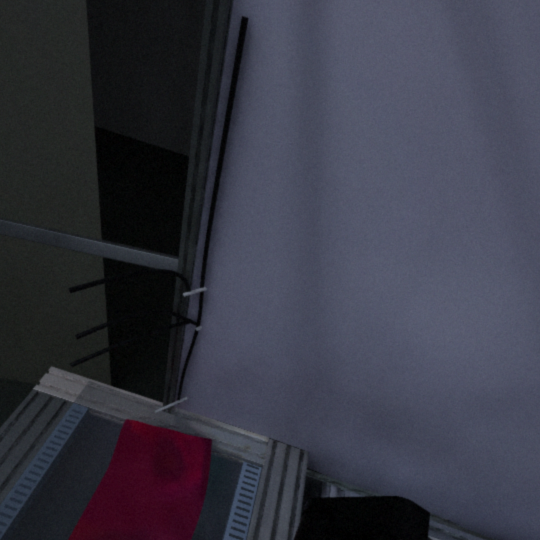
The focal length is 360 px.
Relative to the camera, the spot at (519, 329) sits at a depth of 19 inches.
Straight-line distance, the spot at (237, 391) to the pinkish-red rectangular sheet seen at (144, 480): 9 inches.
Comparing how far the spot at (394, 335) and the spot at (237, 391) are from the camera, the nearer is the spot at (394, 335).
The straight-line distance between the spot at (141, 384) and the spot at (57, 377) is 43 inches.
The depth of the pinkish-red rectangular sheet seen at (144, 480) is 24 inches.
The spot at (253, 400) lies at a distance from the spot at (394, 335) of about 12 inches.
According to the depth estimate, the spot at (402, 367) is 22 inches from the camera.
